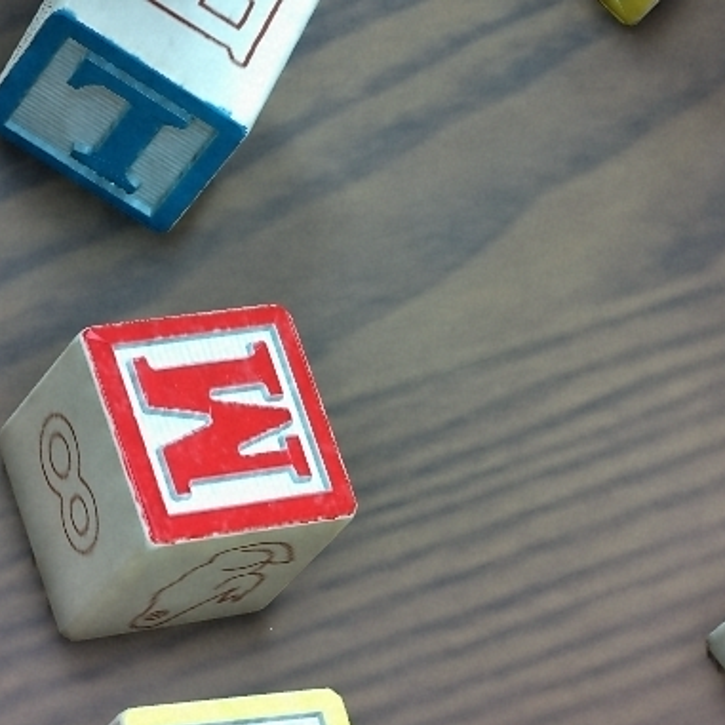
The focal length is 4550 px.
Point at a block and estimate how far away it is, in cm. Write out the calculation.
Location: (177, 467)
Edges: (23, 517), (327, 419)
Size in the image = √((327 − 23)² + (517 − 419)²) = 319 px
Actual size ≈ 4.1 cm
Distance from the camera = focal length × actual size / size in the image = 4550 × 4.1 / 319 = 58.5 cm
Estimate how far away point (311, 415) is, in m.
0.567
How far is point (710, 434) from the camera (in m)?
0.631
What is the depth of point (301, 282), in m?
0.614
